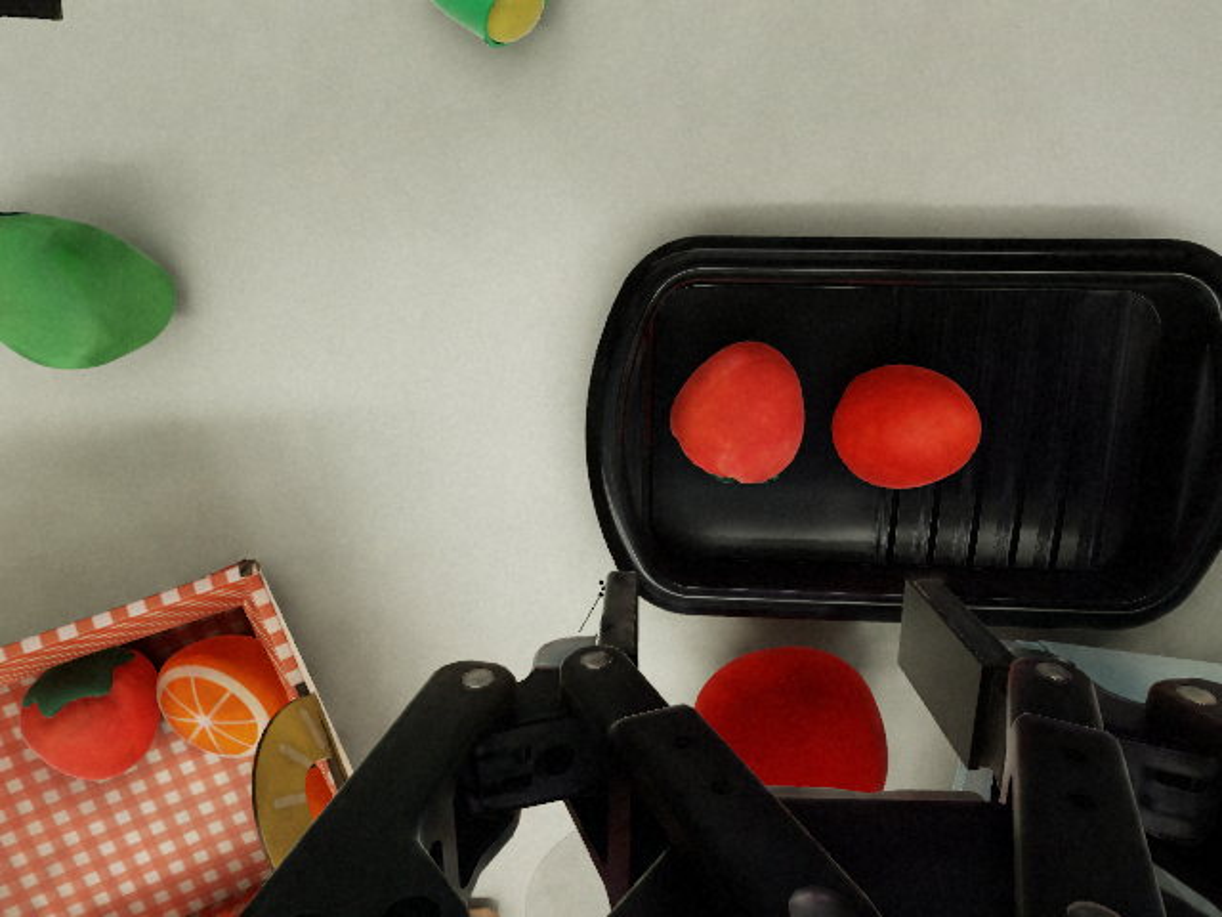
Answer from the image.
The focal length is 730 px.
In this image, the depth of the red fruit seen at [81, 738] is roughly 28.2 cm.
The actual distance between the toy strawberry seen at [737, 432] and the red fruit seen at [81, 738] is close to 27.7 cm.
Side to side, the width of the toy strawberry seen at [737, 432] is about 4.9 cm.
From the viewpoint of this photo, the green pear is 26.6 cm away.
